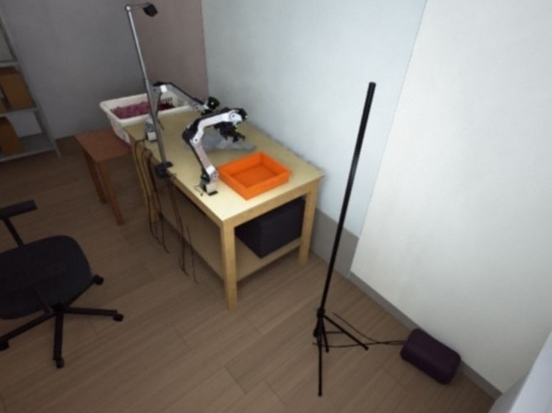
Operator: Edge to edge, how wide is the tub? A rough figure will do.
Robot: 0.4 m
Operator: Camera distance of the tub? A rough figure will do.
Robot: 2.1 m
